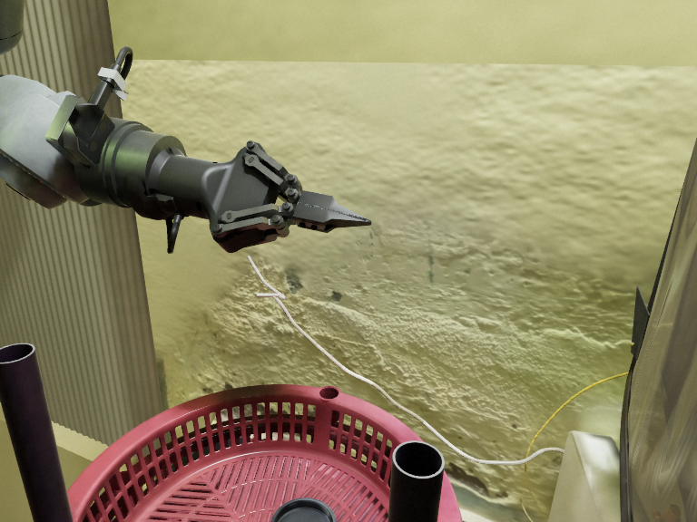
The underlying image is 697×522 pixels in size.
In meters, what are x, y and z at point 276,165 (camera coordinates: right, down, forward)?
(-0.058, -0.077, 0.391)

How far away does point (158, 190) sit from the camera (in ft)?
1.302

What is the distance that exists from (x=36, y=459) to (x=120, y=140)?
24.0cm

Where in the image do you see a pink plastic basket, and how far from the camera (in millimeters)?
(344,478), 479 millimeters

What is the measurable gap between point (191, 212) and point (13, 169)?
0.149 metres

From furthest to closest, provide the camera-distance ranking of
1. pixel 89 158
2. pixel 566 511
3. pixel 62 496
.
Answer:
pixel 566 511 > pixel 89 158 > pixel 62 496

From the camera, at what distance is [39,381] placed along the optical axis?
1.008ft

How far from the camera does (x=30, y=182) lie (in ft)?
1.318

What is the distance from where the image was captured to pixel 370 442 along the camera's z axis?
49.5 centimetres

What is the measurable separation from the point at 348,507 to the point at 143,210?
32.3 cm

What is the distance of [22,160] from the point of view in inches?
15.32

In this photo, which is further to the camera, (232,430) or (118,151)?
(232,430)

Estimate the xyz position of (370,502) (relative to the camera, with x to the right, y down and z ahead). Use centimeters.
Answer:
(2.1, 22.6, 45.3)

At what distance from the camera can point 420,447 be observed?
235 mm

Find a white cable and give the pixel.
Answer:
(258,273)

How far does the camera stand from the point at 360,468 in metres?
0.484

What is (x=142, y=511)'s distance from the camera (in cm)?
43.5

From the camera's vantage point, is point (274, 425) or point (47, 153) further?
point (274, 425)

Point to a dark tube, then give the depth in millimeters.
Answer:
[41, 455], 317 millimeters
